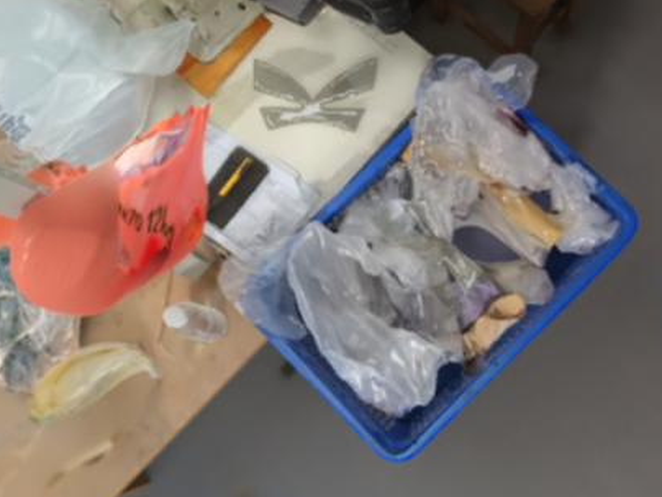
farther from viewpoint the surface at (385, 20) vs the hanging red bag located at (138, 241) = The surface at (385, 20).
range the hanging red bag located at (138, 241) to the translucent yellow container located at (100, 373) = 1.6 feet.
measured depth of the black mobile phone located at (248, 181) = 5.0 feet.
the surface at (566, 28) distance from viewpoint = 7.3 feet.
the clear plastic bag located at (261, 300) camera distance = 4.6 feet.
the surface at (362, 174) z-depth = 4.8 feet.
